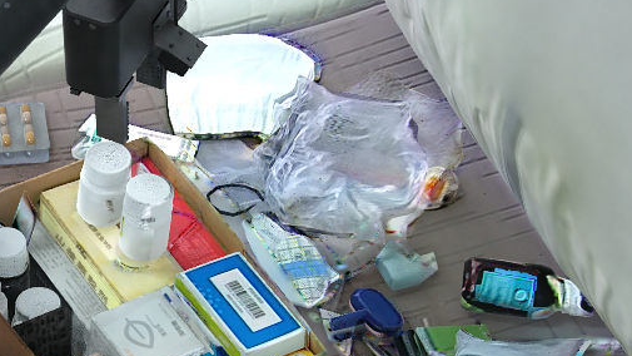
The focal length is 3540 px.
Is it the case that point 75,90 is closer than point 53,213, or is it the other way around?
point 75,90

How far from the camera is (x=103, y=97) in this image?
2.56 metres

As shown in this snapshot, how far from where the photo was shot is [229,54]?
9.918 ft

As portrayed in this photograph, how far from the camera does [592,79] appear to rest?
2677 millimetres

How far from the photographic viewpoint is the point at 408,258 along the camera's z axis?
2.87 meters

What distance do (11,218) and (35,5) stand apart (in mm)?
399

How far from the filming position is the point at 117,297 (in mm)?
2715

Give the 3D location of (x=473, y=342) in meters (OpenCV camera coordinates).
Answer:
(0.124, 0.129, 2.775)

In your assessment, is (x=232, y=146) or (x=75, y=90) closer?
(x=75, y=90)

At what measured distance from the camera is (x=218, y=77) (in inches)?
118.50

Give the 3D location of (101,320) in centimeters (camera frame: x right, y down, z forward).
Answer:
(-16.3, 10.8, 268.9)

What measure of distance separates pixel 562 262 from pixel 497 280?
0.05m

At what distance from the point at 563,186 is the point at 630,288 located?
0.11m

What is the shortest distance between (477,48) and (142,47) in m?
0.36

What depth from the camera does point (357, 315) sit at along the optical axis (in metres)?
2.82

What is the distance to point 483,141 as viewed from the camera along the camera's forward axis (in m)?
2.89
